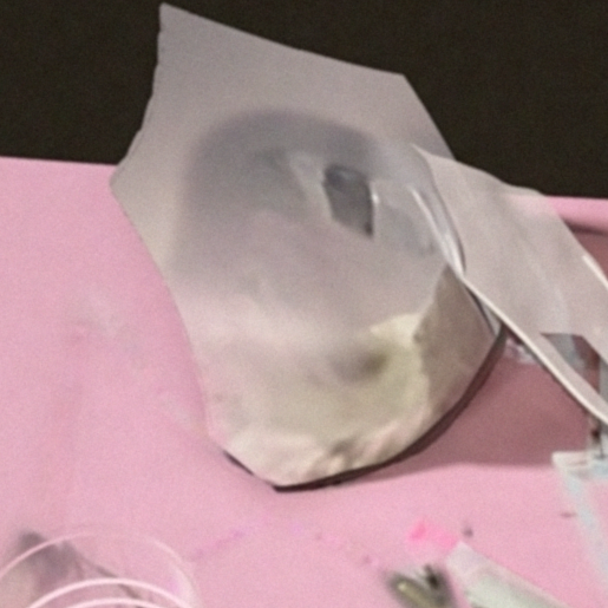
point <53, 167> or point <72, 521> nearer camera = point <72, 521>
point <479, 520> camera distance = 0.603 meters
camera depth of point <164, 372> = 0.640 meters
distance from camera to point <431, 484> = 0.612 meters
